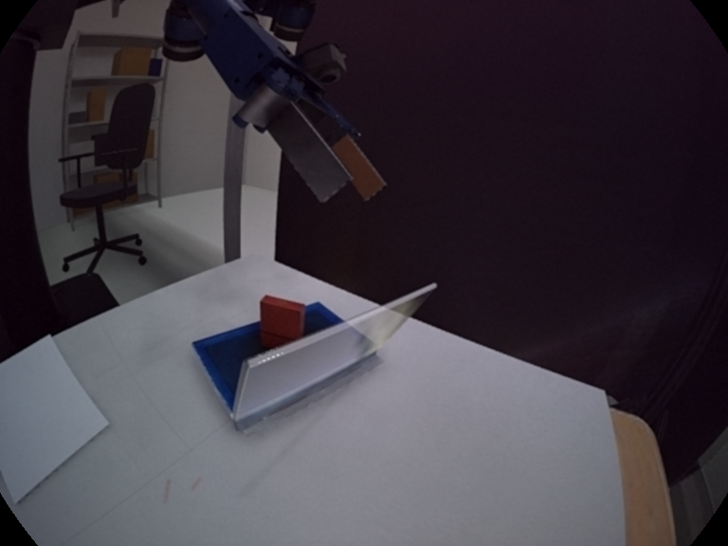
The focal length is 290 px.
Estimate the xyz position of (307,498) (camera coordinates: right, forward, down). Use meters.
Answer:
(-0.032, 0.130, 0.128)

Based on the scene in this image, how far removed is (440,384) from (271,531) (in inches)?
6.97

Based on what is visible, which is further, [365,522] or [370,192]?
[370,192]

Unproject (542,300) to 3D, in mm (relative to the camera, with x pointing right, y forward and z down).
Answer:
(674, 961, 105)

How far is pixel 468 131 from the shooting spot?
3.096 ft

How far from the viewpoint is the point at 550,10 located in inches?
23.26

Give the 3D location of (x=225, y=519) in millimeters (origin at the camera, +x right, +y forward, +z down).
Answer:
(-74, 105, 132)

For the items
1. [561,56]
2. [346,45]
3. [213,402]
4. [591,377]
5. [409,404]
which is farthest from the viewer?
[346,45]

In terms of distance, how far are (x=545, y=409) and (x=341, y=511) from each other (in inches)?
7.79

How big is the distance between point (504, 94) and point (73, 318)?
1.45 metres

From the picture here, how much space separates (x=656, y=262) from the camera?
2.255ft

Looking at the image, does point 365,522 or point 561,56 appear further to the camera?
point 561,56

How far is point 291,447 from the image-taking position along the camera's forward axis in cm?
16.0

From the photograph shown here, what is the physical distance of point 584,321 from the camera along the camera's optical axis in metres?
0.90

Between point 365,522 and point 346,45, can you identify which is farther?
point 346,45

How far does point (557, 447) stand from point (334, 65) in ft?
1.11

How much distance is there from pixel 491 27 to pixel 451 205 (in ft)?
2.42

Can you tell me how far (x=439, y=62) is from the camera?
0.91 meters

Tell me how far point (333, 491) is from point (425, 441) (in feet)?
0.24

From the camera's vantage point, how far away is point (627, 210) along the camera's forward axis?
2.317 ft

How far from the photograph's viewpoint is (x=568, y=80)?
66.9cm

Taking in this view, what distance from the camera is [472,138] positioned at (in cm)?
94.5

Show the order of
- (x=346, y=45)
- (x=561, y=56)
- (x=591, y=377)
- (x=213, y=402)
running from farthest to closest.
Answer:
(x=346, y=45) → (x=591, y=377) → (x=561, y=56) → (x=213, y=402)
